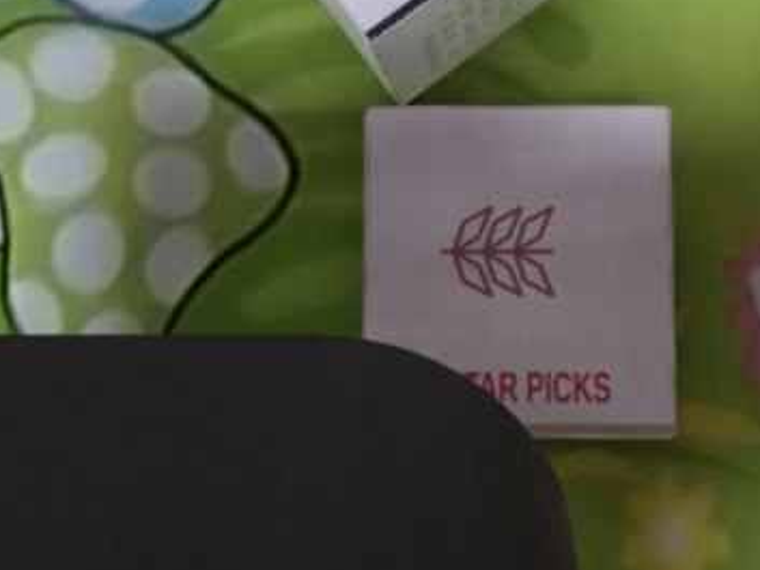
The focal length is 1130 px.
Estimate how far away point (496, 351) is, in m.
0.141
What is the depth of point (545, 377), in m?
0.141
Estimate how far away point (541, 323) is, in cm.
14.2
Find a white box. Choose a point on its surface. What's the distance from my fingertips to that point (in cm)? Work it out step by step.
Where the fingertips would meet: pixel (444, 301), depth ≈ 10.5 cm
White box: pixel (569, 276), depth ≈ 14.2 cm
Ahead = object depth − fingertip depth = 14.2 − 10.5 = 3.7 cm
Right of the fingertips ≈ 1.5 cm
Down from the fingertips ≈ 0.0 cm
Straight-line distance = √(ahead² + right² + down²) = √(3.7² + 1.5² + 0.0²) = 4.0 cm
